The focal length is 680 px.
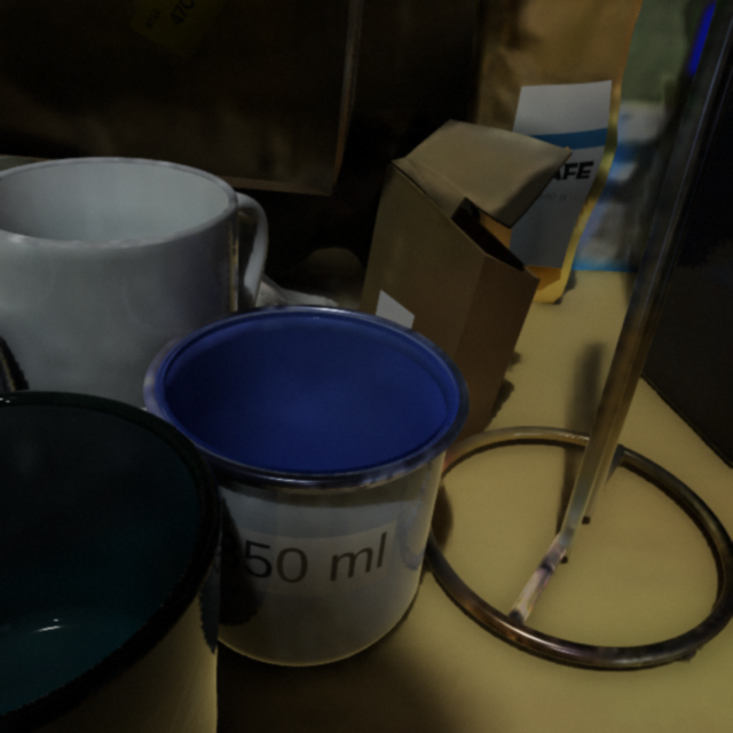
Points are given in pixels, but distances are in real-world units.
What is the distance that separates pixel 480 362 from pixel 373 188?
180 mm

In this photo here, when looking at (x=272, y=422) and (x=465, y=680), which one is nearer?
(x=465, y=680)

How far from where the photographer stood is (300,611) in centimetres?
20.5

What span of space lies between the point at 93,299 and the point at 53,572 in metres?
0.088

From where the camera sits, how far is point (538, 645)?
0.758 ft

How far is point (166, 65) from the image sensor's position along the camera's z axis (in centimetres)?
31.1

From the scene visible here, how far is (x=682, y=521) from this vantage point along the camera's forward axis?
0.303 meters

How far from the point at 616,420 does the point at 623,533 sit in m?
0.061

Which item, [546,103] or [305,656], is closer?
[305,656]

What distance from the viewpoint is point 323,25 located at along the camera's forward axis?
29.7cm

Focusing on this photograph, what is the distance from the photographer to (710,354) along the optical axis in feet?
1.135

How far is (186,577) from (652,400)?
1.050 ft

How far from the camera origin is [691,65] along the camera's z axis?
1.572 ft

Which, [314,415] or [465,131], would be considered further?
[465,131]

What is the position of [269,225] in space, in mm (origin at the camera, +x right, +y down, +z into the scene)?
(-62, -91, 435)

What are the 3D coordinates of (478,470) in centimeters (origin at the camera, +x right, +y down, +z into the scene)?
(5.3, 4.9, 32.1)

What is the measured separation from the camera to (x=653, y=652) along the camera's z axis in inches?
9.10
